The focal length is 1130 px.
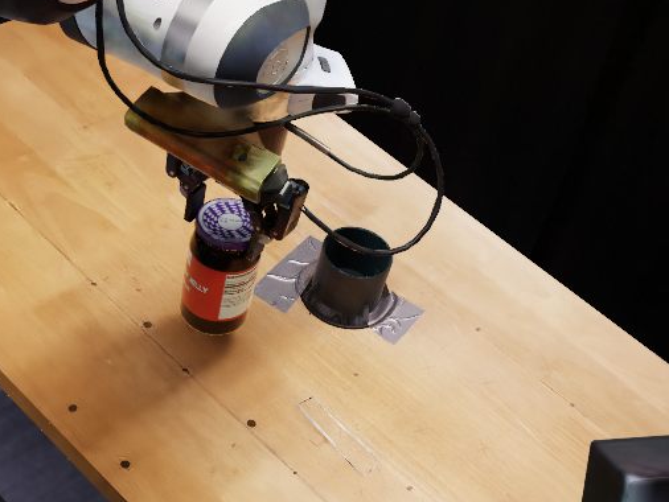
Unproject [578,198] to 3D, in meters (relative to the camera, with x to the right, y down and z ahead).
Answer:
(0.368, -0.079, 1.691)

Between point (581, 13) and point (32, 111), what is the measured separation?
2.315 ft

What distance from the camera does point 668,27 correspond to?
1.464 meters

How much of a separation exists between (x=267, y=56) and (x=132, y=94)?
0.682 m

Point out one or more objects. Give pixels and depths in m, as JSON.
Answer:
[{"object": "black holder", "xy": [353, 297], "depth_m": 1.223}, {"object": "dark jar", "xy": [206, 278], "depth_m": 1.091}]

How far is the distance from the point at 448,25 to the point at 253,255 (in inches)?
28.37

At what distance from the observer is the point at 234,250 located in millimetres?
1066

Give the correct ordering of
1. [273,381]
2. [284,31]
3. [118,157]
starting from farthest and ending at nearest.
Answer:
[118,157] > [273,381] > [284,31]

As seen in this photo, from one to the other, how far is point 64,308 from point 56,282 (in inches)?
1.50

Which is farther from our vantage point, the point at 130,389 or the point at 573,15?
the point at 573,15

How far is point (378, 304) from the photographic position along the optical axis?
4.139 feet

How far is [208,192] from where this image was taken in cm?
134.9

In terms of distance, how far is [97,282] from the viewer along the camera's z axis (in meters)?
1.211

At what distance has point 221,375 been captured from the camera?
115.6 cm

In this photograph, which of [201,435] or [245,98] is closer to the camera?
[245,98]

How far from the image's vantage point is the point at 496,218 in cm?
170.9

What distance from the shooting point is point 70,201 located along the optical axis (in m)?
1.289

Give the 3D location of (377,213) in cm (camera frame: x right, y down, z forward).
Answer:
(5.3, -4.6, 138.6)
